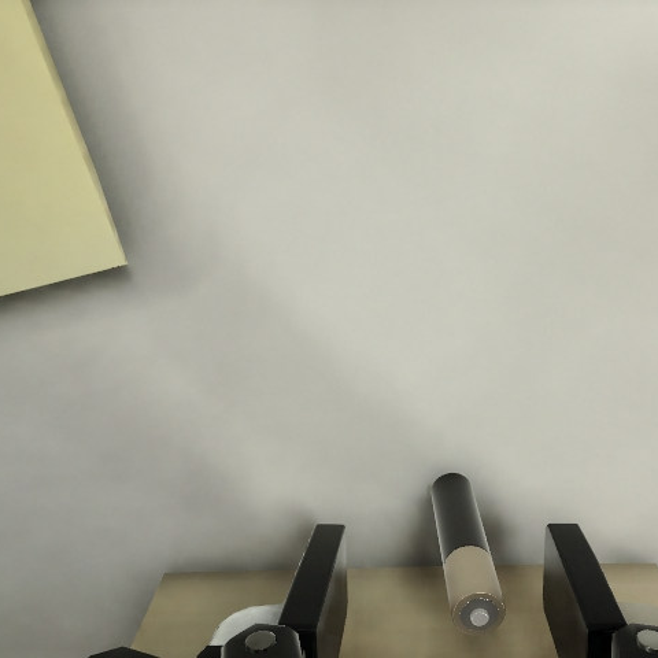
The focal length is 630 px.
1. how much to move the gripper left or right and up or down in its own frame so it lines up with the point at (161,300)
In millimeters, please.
Shift 64 mm left and 58 mm up.
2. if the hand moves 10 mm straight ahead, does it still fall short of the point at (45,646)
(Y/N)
Y
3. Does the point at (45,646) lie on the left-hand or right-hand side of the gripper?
It's left for the point at (45,646).
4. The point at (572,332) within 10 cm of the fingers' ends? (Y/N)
Y
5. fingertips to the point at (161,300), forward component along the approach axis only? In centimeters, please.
Approximately 1.0 cm.
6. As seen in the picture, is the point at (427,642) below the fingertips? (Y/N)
Y.
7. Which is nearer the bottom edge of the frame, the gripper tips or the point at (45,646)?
The point at (45,646) is nearer the bottom of the frame than the gripper tips.
